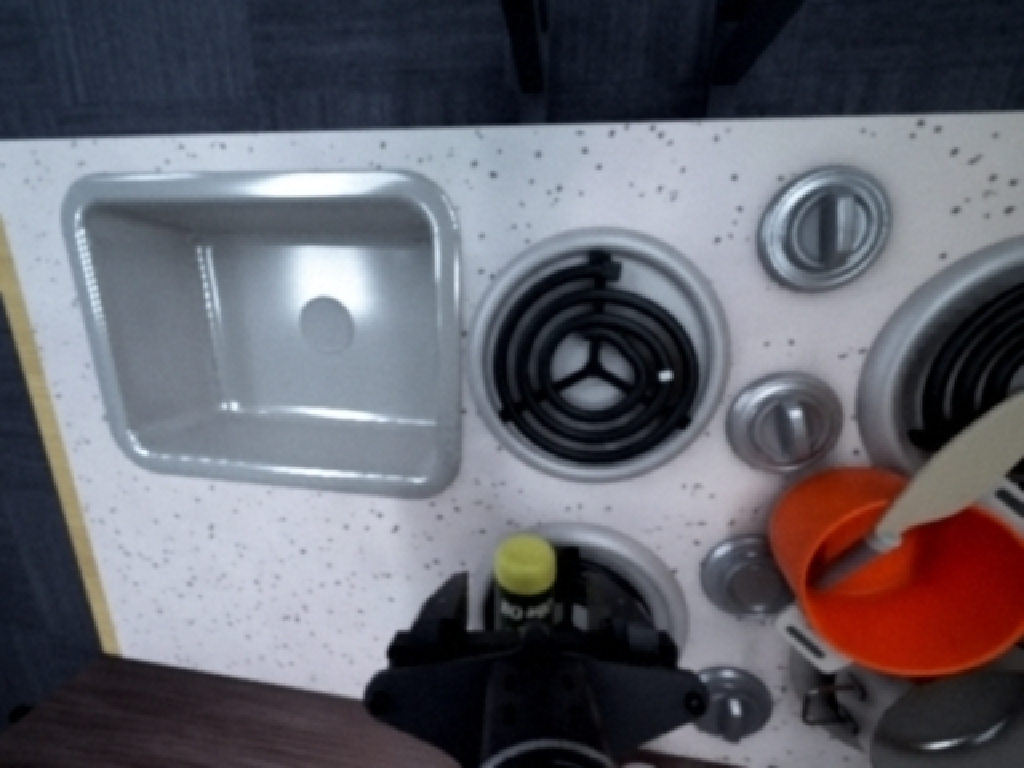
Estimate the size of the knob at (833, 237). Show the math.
True span ≈ 5.5 cm
Edge pixels: (783, 187), (867, 271)
Apparent span = √((867 - 783)² + (271 - 187)²) = 119 px
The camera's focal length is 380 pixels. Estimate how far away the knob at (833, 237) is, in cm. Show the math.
Depth = focal length · true span / apparent span = 380 · 5.5 / 119 = 17.6 cm
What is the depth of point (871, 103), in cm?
64.1
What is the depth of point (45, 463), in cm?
109.2
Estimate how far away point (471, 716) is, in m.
0.114
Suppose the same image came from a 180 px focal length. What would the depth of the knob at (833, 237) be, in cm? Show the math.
Depth = focal length · true span / apparent span = 180 · 5.5 / 119 = 8.3 cm
